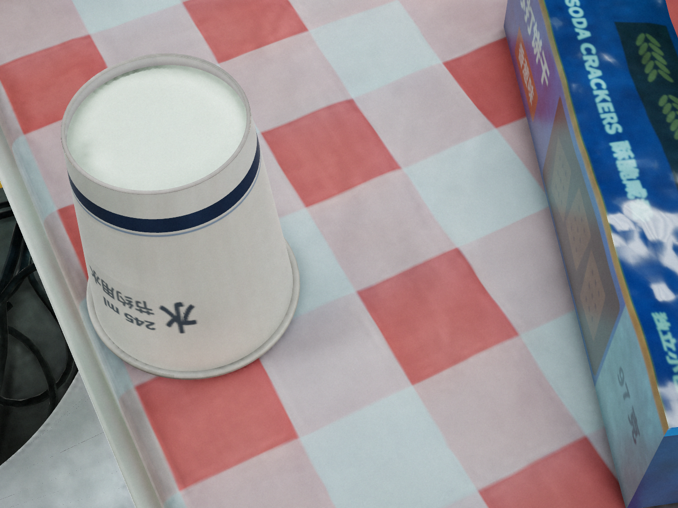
Question: Could you tell me the width of the white paper cup?
[a] 33 millimeters
[b] 59 millimeters
Answer: [b] 59 millimeters

Question: How big is the white paper cup along its longest side?
[a] 220 millimeters
[b] 966 millimeters
[c] 105 millimeters
[d] 461 millimeters
Answer: [c] 105 millimeters

